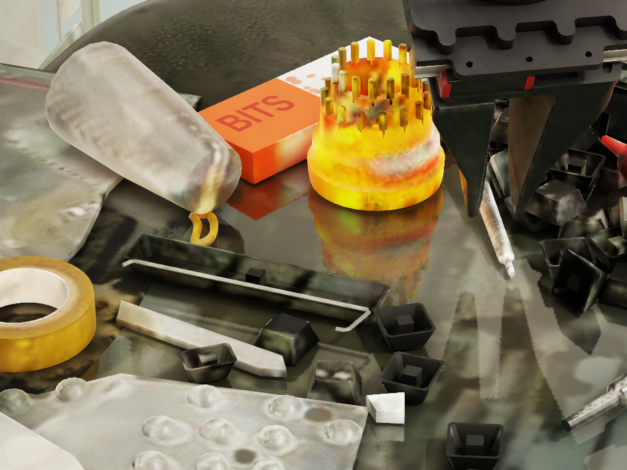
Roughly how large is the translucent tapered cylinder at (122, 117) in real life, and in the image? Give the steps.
True size ≈ 8.4 cm
Endpoints: (61, 65), (222, 203)
Apparent size = √((222 - 61)² + (203 - 65)²) = 212 px
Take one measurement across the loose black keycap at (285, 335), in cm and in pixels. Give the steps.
True size ≈ 1.8 cm
Endpoints: (265, 325), (311, 349)
Apparent size = √((311 - 265)² + (349 - 325)²) = 52 px
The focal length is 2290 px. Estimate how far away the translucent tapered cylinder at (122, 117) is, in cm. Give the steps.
Depth = focal length × true size / apparent size = 2290 × 8.4 / 212 = 90.7 cm
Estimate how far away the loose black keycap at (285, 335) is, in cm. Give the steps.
Depth = focal length × true size / apparent size = 2290 × 1.8 / 52 = 79.3 cm
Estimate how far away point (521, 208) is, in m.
0.830
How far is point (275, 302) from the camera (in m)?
0.811
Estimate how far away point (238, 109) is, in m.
0.905
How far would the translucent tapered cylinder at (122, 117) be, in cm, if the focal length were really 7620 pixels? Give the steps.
Depth = focal length × true size / apparent size = 7620 × 8.4 / 212 = 301.9 cm
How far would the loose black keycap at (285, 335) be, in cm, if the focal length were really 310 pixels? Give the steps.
Depth = focal length × true size / apparent size = 310 × 1.8 / 52 = 10.7 cm
